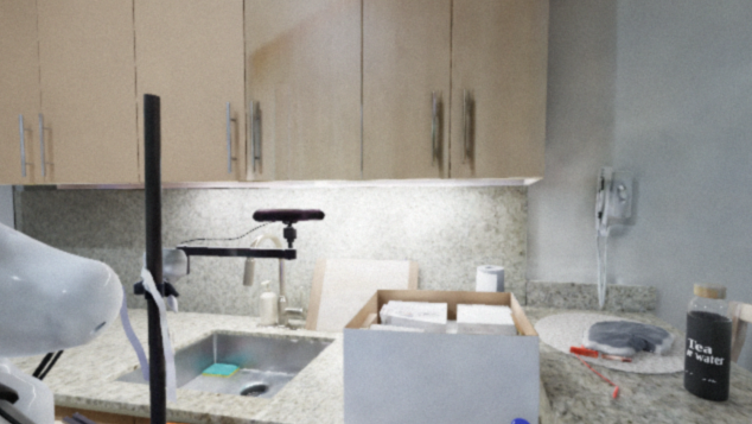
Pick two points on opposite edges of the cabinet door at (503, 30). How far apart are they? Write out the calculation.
Physical size ≈ 27.8 cm
Edges: (451, 29), (547, 31)
Size in pixels = √((547 - 451)² + (31 - 29)²) = 96 px
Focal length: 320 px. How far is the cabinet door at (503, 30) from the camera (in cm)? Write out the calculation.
Depth = focal length · physical size / size in pixels = 320 · 27.8 / 96 = 92.7 cm
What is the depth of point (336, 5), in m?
1.025
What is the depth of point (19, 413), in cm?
10.6
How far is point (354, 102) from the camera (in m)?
1.029
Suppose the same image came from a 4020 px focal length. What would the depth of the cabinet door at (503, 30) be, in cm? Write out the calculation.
Depth = focal length · physical size / size in pixels = 4020 · 27.8 / 96 = 1164.1 cm
